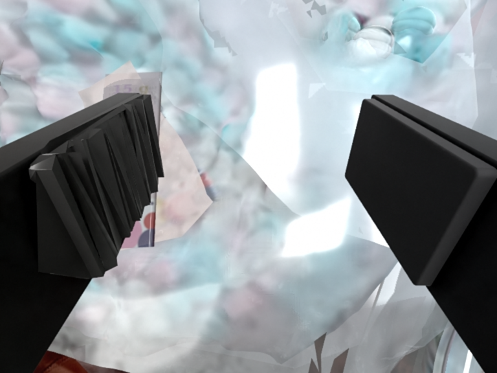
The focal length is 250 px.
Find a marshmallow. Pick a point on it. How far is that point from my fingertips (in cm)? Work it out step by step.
Where the fingertips would meet: pixel (255, 139), depth ≈ 8.3 cm
Marshmallow: pixel (380, 39), depth ≈ 16.5 cm
Ahead = object depth - fingertip depth = 16.5 - 8.3 = 8.2 cm
Right of the fingertips ≈ 8.4 cm
Down from the fingertips ≈ -8.1 cm
Distance = √(ahead² + right² + down²) = √(8.2² + 8.4² + (-8.1)²) = 14.3 cm
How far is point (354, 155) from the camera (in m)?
0.081
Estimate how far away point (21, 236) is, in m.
0.037
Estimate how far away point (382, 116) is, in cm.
6.4
